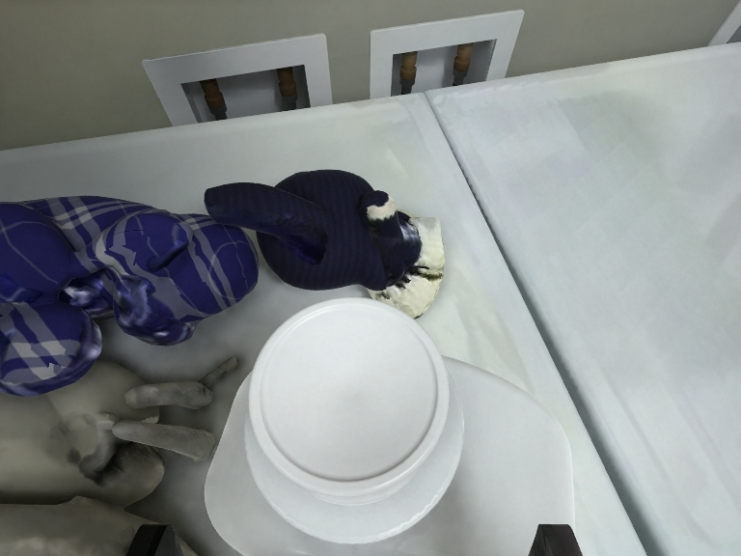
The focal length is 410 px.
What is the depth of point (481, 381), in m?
0.154
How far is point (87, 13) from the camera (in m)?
0.531
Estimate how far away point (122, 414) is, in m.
0.308
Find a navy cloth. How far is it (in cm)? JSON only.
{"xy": [349, 249], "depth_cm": 37.3}
